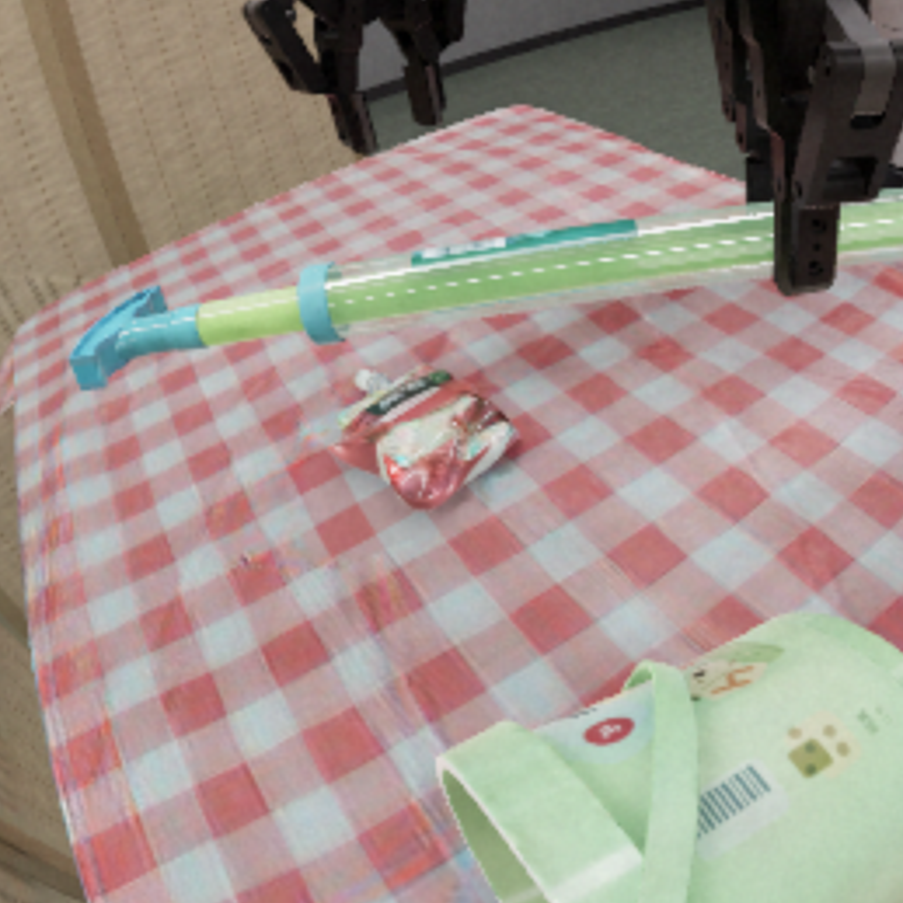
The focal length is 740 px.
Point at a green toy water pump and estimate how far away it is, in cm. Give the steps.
Pixel: (357, 312)
Opposite edges: (416, 251), (428, 324)
Span in the image = sqrt((428 - 416)**2 + (324 - 251)**2) = 74 px
Physical span ~ 2.6 cm
Depth = focal length * physical span / span in the image = 740 * 2.6 / 74 = 26.0 cm
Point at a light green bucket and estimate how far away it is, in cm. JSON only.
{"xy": [796, 761], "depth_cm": 15.7}
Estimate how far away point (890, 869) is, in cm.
13.9
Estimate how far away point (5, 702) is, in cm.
72.8
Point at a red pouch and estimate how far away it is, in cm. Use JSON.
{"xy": [430, 416], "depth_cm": 43.0}
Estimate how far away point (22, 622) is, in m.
0.935
